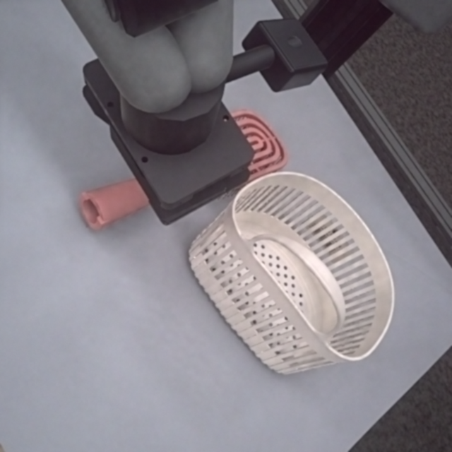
measured depth of the pink hairbrush at (114, 207) (inches) = 17.2
the white slotted basket at (289, 246) width (inches) = 6.6
the white slotted basket at (289, 246) to the pink hairbrush at (114, 207) straight line (inches) = 6.2
